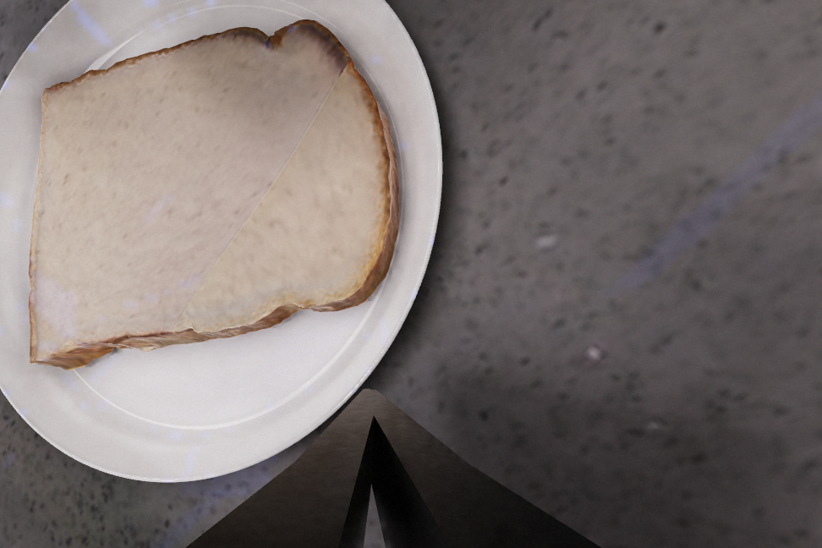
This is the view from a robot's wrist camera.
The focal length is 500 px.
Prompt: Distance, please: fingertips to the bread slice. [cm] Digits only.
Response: 8.6

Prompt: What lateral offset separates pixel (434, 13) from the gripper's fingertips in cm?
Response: 2.4 to the right

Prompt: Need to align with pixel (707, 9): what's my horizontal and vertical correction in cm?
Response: 9.8 to the right; 8.1 up

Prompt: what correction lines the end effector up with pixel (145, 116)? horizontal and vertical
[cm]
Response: 7.6 to the left; 5.0 up

